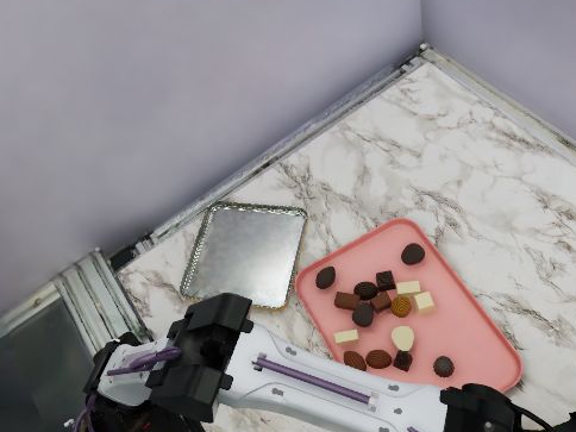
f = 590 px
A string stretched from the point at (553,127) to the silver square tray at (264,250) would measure 53.9 centimeters.
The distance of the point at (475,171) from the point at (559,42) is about 23.7 centimeters.
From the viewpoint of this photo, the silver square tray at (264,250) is 98.3 centimeters away.
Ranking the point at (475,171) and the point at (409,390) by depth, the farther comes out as the point at (475,171).
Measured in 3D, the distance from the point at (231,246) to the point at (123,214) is 20.3 centimeters.
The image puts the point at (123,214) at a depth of 103.7 centimeters.
